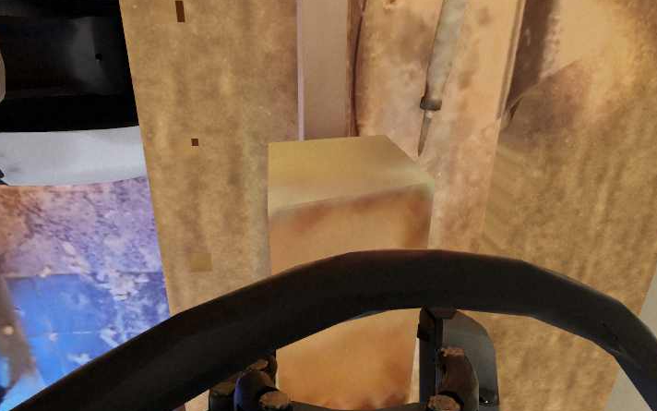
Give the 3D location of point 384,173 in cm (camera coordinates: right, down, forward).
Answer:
(1.9, -1.1, 13.0)

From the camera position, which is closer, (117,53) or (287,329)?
(287,329)

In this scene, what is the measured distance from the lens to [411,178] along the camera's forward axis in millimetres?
123

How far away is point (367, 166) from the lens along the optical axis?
0.451ft

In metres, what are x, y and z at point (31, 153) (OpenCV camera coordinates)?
(-0.687, -0.120, 0.914)

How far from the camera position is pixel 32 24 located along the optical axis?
2.740 feet

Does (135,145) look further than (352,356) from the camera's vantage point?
Yes

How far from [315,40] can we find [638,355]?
0.155 m

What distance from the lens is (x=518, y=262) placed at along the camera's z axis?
4.2 centimetres

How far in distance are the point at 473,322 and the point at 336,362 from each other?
52 mm

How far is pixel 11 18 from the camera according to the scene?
0.802 m

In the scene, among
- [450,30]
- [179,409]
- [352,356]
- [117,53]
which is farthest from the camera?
[117,53]

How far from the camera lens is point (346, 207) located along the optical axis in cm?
11.6

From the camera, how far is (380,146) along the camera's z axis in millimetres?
161

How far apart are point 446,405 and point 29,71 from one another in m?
1.087

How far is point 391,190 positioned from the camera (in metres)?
0.117
